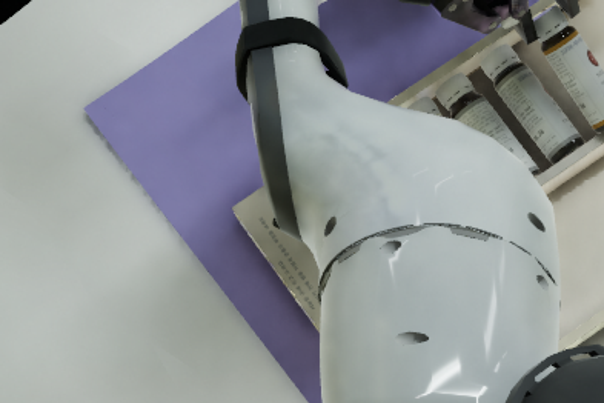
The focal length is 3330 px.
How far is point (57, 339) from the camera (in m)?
1.975
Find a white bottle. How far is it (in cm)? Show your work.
Location: (563, 51)
Edge pixels: (568, 90), (602, 68)
Size in pixels = sqrt((602 - 568)**2 + (90 - 68)**2) = 40 px
Actual size ~ 2.4 cm
Depth = focal length * actual size / size in pixels = 3330 * 2.4 / 40 = 199.8 cm
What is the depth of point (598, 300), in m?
1.981
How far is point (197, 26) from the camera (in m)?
2.021
